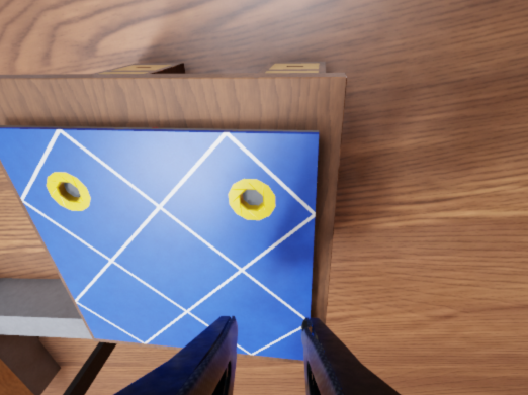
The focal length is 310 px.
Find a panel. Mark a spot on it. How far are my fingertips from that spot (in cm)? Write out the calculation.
Where the fingertips would meet: at (268, 337), depth ≈ 10.8 cm
Panel: at (172, 247), depth ≈ 13.5 cm
Forward = object depth − fingertip depth = 13.5 − 10.8 = 2.7 cm
Right of the fingertips ≈ -4.3 cm
Down from the fingertips ≈ -2.8 cm
Total distance = √(forward² + right² + down²) = √(2.7² + (-4.3)² + (-2.8)²) = 5.8 cm
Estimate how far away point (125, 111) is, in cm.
11.3
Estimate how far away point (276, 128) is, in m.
0.110
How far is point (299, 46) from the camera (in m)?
0.199
